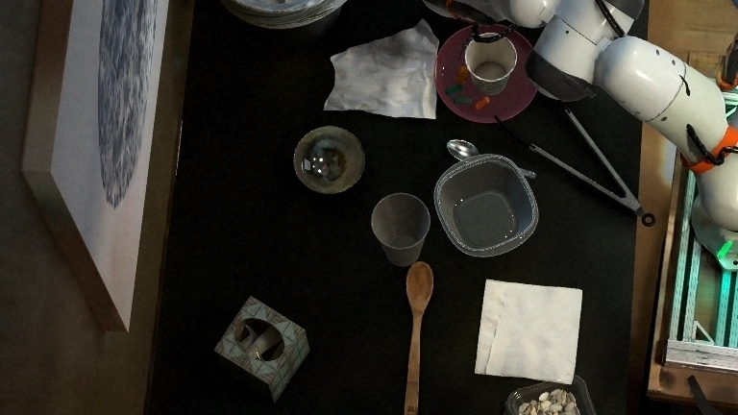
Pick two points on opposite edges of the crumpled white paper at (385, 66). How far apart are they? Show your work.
Actual size ≈ 17.8 cm
Edges: (333, 64), (434, 69)
Apparent size = √((434 − 333)² + (69 − 64)²) = 101 px
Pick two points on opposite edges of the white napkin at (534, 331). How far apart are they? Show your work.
Actual size ≈ 16.6 cm
Edges: (480, 326), (578, 336)
Apparent size = √((578 − 480)² + (336 − 326)²) = 99 px
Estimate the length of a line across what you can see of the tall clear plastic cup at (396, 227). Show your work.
Actual size ≈ 9.6 cm
Edges: (371, 218), (424, 237)
Apparent size = √((424 − 371)² + (237 − 218)²) = 56 px
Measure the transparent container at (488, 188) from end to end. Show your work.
Actual size ≈ 17.6 cm
Edges: (463, 160), (508, 250)
Apparent size = √((508 − 463)² + (250 − 160)²) = 101 px
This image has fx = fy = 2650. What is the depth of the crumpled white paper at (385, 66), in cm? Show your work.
Depth = focal length × actual size ÷ apparent size = 2650 × 17.8 ÷ 101 = 467.0 cm
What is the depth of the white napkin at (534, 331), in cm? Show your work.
Depth = focal length × actual size ÷ apparent size = 2650 × 16.6 ÷ 99 = 444.3 cm
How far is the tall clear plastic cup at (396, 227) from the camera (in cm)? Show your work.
Depth = focal length × actual size ÷ apparent size = 2650 × 9.6 ÷ 56 = 454.3 cm
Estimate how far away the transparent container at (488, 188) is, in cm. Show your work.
Depth = focal length × actual size ÷ apparent size = 2650 × 17.6 ÷ 101 = 461.8 cm
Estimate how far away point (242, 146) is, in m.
4.598
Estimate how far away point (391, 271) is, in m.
4.519
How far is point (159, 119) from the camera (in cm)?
441.7
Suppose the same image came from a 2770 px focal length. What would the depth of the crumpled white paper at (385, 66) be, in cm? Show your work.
Depth = focal length × actual size ÷ apparent size = 2770 × 17.8 ÷ 101 = 488.2 cm
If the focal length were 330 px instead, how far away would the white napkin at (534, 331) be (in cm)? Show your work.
Depth = focal length × actual size ÷ apparent size = 330 × 16.6 ÷ 99 = 55.3 cm
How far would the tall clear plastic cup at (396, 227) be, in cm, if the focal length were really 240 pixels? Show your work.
Depth = focal length × actual size ÷ apparent size = 240 × 9.6 ÷ 56 = 41.1 cm
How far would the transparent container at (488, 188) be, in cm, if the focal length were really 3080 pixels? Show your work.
Depth = focal length × actual size ÷ apparent size = 3080 × 17.6 ÷ 101 = 536.7 cm
